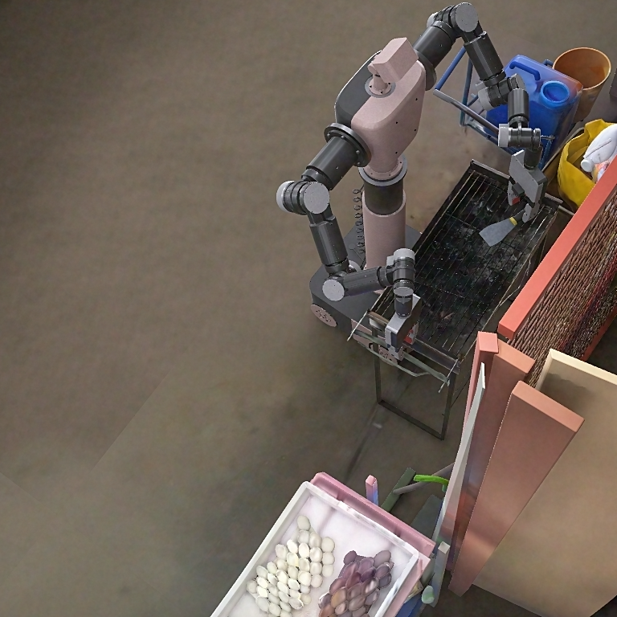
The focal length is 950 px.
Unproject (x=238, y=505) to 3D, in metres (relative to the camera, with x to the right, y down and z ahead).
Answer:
(-0.282, 0.793, 3.812)

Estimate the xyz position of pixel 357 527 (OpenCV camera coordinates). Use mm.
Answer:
(139, 624, 2705)

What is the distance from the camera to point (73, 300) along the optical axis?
4281mm

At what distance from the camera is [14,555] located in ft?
12.484

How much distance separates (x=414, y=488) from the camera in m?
3.540

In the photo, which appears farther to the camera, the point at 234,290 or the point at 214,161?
the point at 214,161

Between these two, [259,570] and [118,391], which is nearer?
[259,570]

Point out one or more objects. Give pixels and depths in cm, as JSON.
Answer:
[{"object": "white box", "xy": [377, 539], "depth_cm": 267.5}, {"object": "metal scraper", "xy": [492, 235], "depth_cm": 329.2}, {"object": "white ovals", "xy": [271, 591], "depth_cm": 262.3}, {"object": "purple ovals", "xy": [345, 598], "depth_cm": 256.7}]

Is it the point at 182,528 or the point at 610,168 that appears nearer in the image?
the point at 610,168

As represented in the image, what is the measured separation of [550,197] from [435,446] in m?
1.140

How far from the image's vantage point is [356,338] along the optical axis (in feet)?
13.111

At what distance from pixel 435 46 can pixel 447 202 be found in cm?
64.3

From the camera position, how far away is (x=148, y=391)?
4.059 m

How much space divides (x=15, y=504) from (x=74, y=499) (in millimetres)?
246

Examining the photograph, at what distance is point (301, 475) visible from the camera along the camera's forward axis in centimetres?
384.3

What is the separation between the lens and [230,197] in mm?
4445

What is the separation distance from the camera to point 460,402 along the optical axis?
12.843 ft

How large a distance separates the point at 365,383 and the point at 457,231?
0.934m
